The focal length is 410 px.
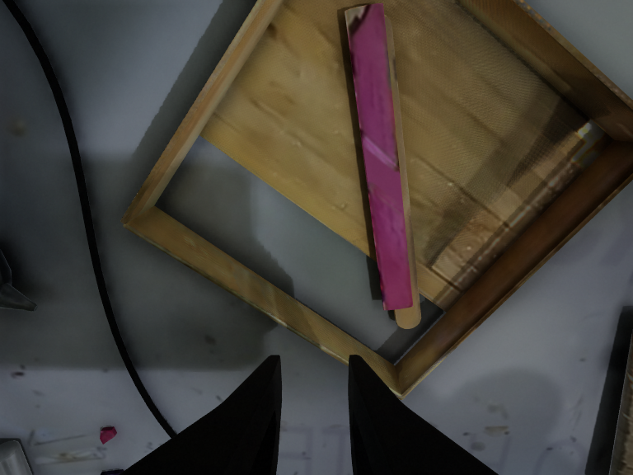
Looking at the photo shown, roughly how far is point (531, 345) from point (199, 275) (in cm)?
12.6

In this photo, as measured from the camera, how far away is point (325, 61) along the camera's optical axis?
11.7 cm

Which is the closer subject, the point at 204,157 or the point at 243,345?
the point at 204,157

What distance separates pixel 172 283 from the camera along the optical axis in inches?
5.80

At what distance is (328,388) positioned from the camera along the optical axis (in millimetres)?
163

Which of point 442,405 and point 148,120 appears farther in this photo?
point 442,405

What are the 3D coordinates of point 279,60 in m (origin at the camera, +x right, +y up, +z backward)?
(-0.011, 0.051, -0.118)

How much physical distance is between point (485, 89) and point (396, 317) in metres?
0.079

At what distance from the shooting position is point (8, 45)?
0.120 m

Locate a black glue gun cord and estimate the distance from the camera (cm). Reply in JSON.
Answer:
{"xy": [53, 80], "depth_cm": 12.1}

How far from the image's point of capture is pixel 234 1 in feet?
0.376

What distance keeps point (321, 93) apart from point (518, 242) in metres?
0.080

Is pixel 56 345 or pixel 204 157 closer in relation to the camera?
pixel 204 157

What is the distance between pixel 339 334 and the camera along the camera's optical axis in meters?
0.147

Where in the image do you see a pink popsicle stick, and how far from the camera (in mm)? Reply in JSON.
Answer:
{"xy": [368, 39], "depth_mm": 111}

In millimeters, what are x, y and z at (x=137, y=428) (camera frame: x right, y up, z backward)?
(-76, -81, -173)

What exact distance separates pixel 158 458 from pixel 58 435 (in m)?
0.156

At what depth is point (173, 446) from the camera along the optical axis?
0.062 m

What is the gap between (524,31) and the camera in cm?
10.2
